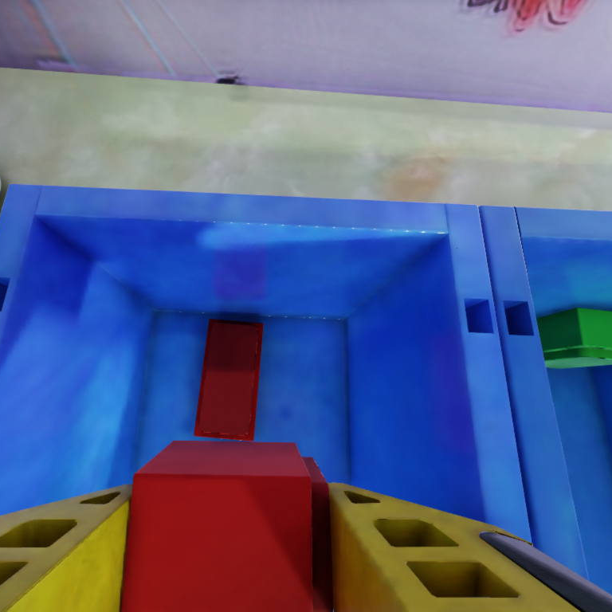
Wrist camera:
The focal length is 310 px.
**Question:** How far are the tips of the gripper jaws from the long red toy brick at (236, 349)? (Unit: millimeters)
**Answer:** around 95 millimetres

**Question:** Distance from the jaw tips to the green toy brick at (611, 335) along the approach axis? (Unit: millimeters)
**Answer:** around 76 millimetres

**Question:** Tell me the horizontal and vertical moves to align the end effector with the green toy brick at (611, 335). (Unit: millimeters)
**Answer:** right 177 millimetres, then up 24 millimetres

